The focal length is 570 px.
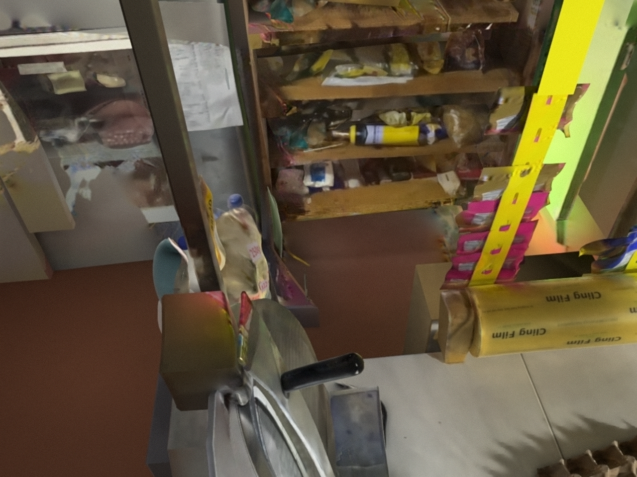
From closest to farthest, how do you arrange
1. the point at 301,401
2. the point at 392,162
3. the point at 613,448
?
the point at 301,401, the point at 613,448, the point at 392,162

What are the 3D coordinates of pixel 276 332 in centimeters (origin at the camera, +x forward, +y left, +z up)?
(74.8, 5.4, -12.3)

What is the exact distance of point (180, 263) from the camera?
745 millimetres

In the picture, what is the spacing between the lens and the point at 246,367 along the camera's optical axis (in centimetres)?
57.6

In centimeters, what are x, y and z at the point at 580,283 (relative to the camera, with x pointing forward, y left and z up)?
(97.5, -44.8, -7.7)

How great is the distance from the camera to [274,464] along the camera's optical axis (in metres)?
0.623

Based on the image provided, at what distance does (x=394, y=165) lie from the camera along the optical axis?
2.304 meters

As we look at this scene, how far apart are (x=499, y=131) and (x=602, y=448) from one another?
1.754 ft

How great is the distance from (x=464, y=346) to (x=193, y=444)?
1.627 ft

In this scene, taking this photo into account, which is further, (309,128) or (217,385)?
(309,128)

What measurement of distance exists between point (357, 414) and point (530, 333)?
1.049 ft

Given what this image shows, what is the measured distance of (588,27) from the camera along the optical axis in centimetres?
65.1

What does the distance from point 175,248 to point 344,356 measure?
277 mm

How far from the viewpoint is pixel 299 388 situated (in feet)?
2.094

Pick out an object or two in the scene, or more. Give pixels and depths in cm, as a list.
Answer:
- pink snack sachet (461, 263): 96.4 cm
- metallic slicer (221, 420): 56.3 cm

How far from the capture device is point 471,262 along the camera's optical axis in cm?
96.3

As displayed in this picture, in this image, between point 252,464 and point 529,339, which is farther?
point 529,339

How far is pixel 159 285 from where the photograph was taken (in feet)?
2.546
